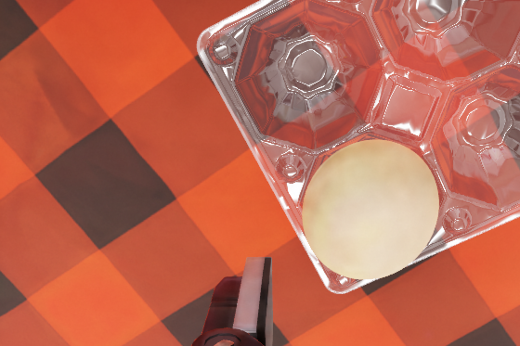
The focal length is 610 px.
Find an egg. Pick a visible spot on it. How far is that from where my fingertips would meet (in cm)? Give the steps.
Where the fingertips would meet: pixel (414, 271), depth ≈ 17.0 cm
Egg: pixel (380, 212), depth ≈ 18.0 cm
Ahead = object depth − fingertip depth = 18.0 − 17.0 = 1.0 cm
Right of the fingertips ≈ -0.8 cm
Down from the fingertips ≈ -1.6 cm
Straight-line distance = √(ahead² + right² + down²) = √(1.0² + (-0.8)² + (-1.6)²) = 2.0 cm
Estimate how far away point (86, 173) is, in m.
0.244
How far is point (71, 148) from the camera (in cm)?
24.1
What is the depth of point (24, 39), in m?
0.226
